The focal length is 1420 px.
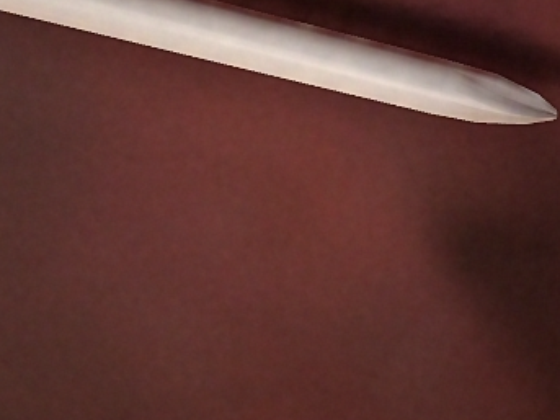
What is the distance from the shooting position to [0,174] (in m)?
0.147

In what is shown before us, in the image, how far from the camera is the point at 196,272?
160 millimetres

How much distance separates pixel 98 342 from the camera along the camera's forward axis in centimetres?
17.0

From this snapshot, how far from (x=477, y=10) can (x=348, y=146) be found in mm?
21

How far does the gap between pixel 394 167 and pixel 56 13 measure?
47 mm

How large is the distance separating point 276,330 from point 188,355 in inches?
0.46

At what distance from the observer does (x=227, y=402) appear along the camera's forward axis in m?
0.180

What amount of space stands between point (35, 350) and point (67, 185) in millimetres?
30

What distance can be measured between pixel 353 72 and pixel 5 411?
8.0 cm

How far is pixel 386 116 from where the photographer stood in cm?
14.3

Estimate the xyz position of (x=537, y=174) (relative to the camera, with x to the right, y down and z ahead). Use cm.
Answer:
(2.7, -0.4, 15.0)

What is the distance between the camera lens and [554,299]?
6.57 inches

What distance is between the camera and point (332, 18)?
133 millimetres

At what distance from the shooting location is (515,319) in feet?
0.556

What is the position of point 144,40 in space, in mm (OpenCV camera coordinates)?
(-11, -14, 117)

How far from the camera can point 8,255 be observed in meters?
0.157

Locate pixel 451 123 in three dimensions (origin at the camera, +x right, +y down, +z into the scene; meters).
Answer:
(0.017, -0.009, 0.144)
